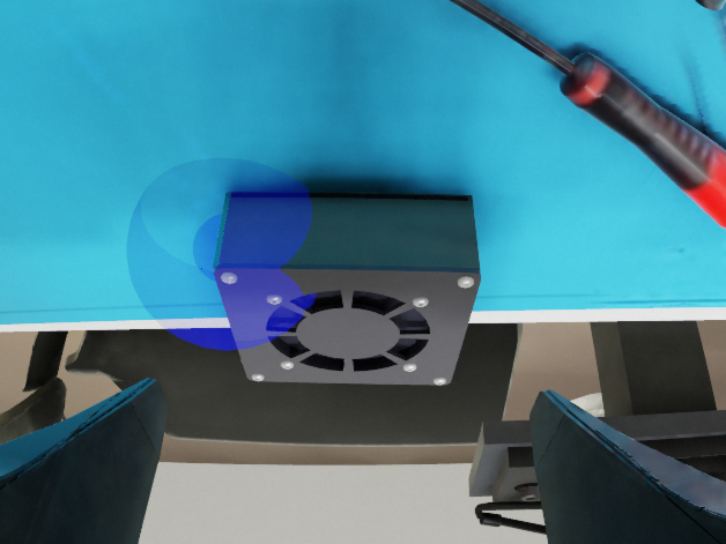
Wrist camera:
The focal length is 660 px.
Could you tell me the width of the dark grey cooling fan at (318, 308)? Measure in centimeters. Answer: 8.7 cm.
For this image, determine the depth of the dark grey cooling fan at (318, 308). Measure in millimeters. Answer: 167 mm.
